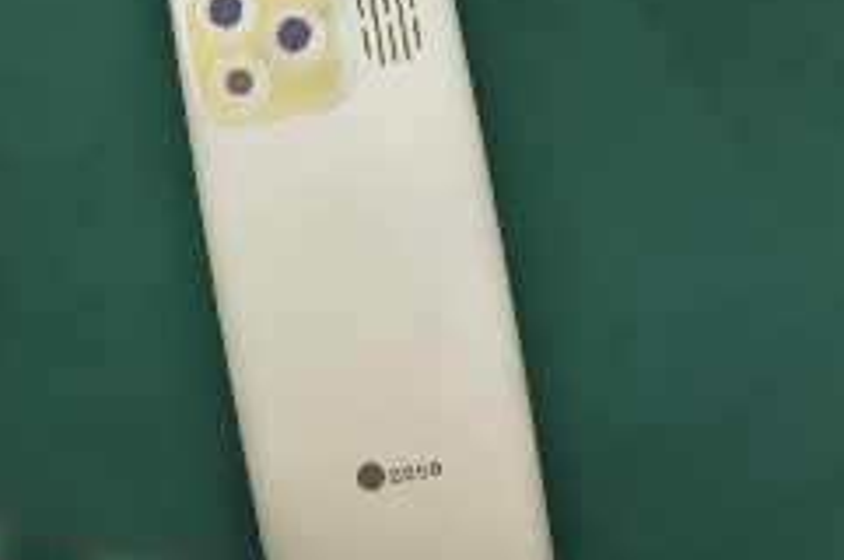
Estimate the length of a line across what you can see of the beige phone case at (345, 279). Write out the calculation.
Real size ≈ 5.4 cm
Edge pixels: (217, 302), (504, 252)
Size in pixels = √((504 - 217)² + (302 - 252)²) = 291 px
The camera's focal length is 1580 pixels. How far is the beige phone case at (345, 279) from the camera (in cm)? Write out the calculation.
Depth = focal length × real size / size in pixels = 1580 × 5.4 / 291 = 29.3 cm
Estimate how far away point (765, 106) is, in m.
0.302
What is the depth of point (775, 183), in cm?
30.3
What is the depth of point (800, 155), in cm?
30.3
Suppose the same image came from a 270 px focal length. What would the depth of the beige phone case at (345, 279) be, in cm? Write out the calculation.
Depth = focal length × real size / size in pixels = 270 × 5.4 / 291 = 5.0 cm
